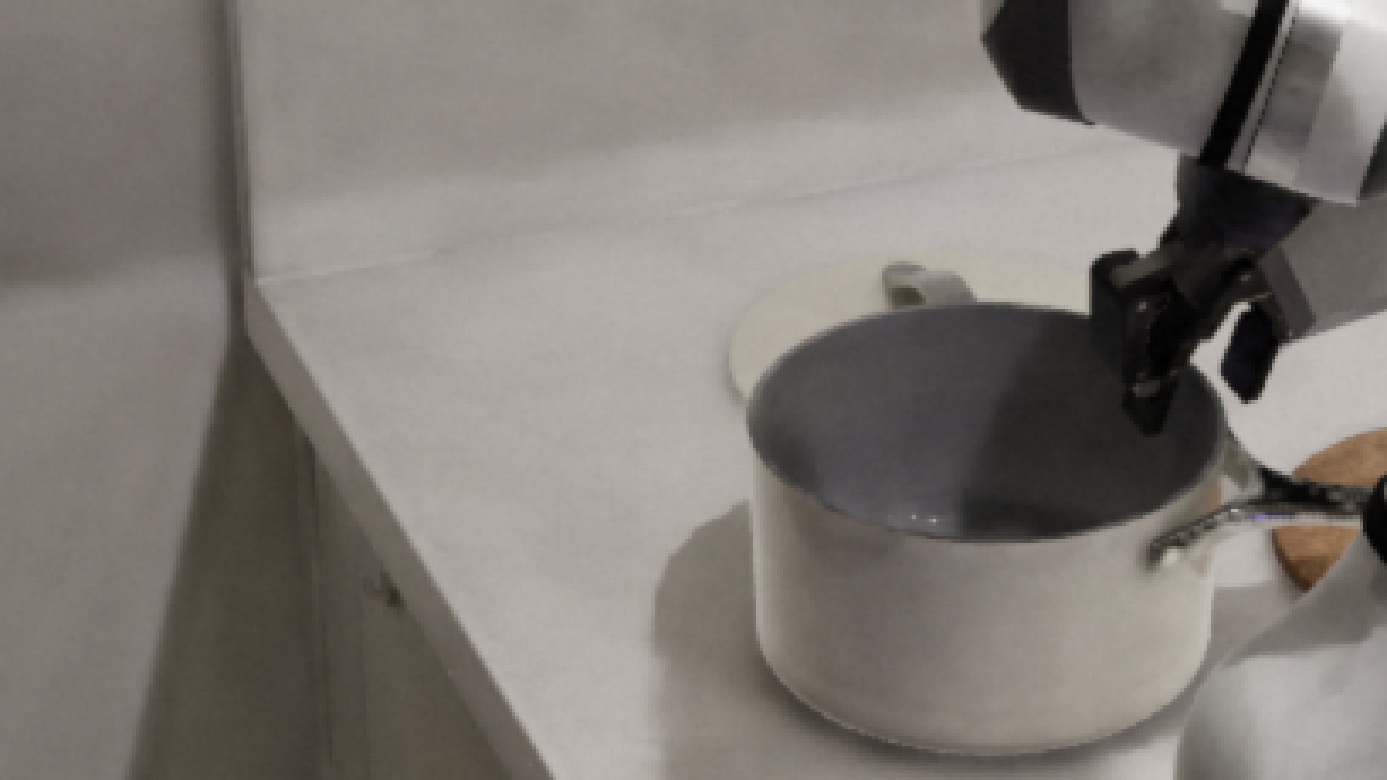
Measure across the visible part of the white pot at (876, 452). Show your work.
Physical span ≈ 21.4 cm
Opposite edges: (753, 527), (1275, 527)
Apparent span = 1275 - 753 = 522 px
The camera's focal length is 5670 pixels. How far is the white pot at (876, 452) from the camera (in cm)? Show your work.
Depth = focal length × physical span / apparent span = 5670 × 21.4 / 522 = 232.4 cm
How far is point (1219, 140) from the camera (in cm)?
210.6
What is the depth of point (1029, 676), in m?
2.31
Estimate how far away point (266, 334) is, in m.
2.64
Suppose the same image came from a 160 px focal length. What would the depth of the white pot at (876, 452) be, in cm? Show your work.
Depth = focal length × physical span / apparent span = 160 × 21.4 / 522 = 6.6 cm
